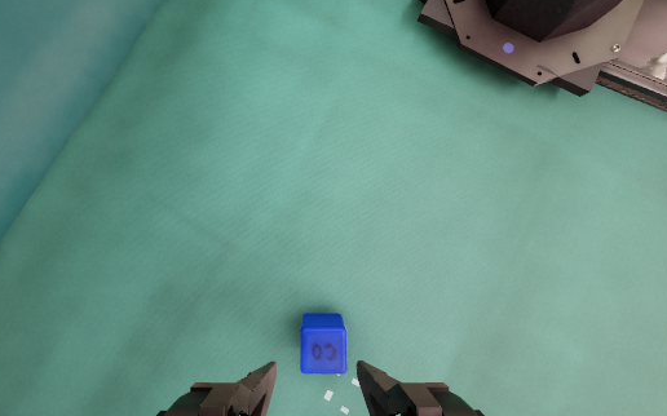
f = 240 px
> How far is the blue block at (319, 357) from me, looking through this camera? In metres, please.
About 0.203 metres.
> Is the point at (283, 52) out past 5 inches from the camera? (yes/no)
yes
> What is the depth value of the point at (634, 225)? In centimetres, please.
It's roughly 28.6 centimetres from the lens.
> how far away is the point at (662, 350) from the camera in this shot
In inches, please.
I'd estimate 10.8 inches.
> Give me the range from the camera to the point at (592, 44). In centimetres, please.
It's 27.3 centimetres away.
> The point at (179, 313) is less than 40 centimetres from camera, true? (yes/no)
yes
